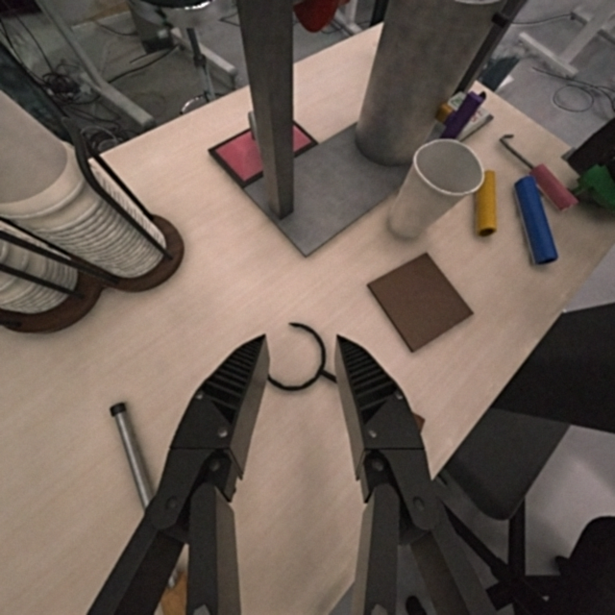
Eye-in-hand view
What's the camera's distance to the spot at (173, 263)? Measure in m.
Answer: Roughly 0.257 meters.
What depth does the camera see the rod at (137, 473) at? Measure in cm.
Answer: Roughly 19.7 centimeters.
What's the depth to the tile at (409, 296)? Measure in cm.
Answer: Roughly 26.9 centimeters.
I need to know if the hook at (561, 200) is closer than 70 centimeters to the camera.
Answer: Yes.
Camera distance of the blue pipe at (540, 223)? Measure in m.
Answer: Roughly 0.296 meters.
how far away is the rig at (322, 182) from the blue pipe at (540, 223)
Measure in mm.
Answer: Roughly 314 millimeters.
